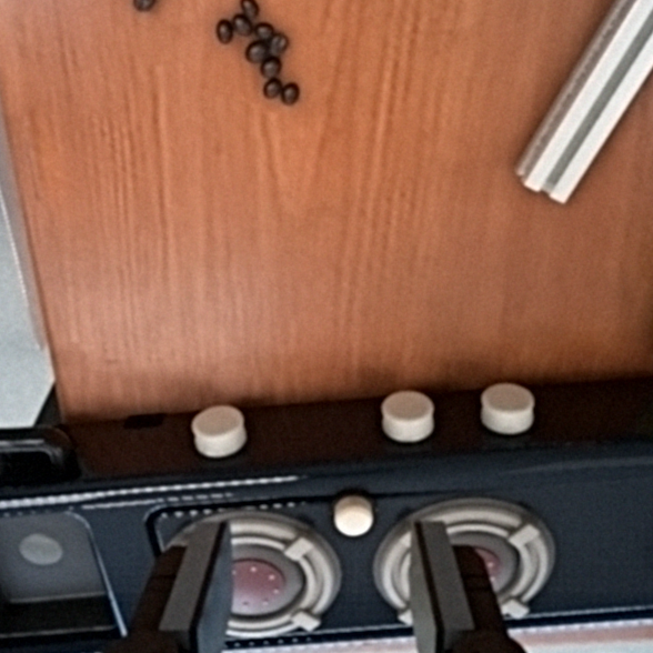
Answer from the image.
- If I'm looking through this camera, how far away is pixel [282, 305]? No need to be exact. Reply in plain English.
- Somewhere near 0.39 m.
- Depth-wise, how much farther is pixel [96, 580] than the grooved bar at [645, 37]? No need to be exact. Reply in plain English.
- Estimated 0.14 m.
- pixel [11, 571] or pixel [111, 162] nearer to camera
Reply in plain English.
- Pixel [111, 162], it seems.
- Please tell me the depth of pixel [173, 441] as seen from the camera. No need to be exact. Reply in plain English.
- Somewhere near 0.39 m.
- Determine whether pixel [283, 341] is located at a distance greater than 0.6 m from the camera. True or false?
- False
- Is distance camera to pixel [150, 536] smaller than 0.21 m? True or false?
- False
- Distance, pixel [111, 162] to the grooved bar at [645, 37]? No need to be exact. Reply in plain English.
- About 0.23 m apart.
